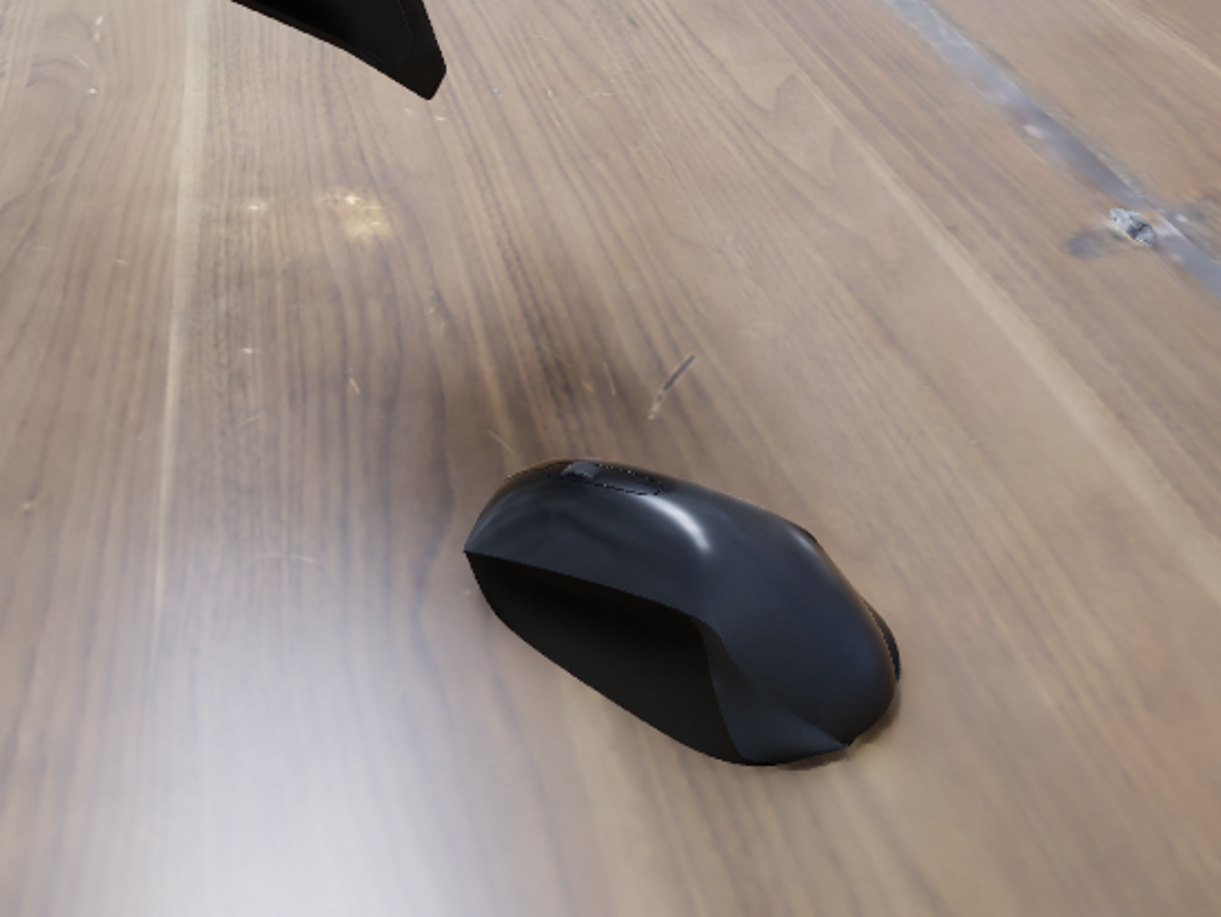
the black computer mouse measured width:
0.061 meters
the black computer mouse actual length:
0.115 meters
